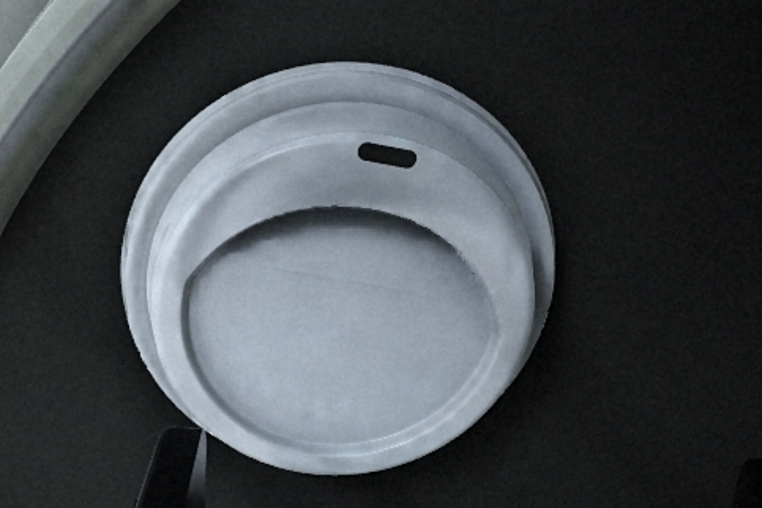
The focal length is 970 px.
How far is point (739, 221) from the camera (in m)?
0.201
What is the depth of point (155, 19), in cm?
17.9
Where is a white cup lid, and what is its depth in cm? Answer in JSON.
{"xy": [268, 289], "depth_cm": 19.0}
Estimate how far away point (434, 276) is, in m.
0.191
